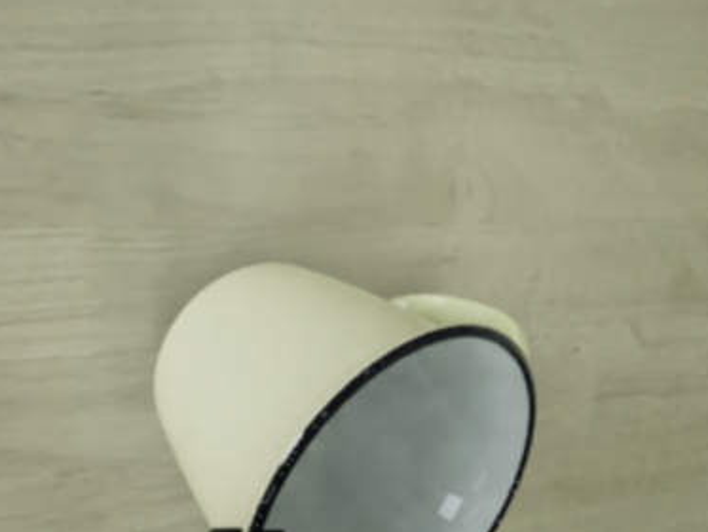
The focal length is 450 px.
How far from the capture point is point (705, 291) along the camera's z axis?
273 mm

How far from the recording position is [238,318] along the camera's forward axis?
0.122 m

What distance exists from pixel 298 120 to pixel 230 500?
0.143 m

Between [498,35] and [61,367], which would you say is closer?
[61,367]

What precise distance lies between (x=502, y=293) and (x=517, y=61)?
0.334ft

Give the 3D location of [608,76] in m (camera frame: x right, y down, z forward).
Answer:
(0.109, -0.084, 0.234)

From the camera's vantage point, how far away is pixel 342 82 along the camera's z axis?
18.8 cm

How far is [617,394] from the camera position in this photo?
263 mm

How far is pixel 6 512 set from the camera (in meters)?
0.155

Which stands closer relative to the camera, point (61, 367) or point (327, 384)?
point (327, 384)

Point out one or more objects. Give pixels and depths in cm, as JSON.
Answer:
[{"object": "yellow mug", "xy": [340, 447], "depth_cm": 17.6}]

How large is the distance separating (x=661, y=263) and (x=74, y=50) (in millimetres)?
285

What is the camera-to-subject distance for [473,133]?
0.213 meters

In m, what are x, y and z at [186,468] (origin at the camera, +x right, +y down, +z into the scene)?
(-0.047, 0.056, 0.113)

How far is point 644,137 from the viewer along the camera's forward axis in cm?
24.6

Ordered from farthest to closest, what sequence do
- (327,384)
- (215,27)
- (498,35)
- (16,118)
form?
(498,35) → (215,27) → (16,118) → (327,384)

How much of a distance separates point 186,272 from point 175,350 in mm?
51

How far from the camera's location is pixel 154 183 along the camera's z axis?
164mm
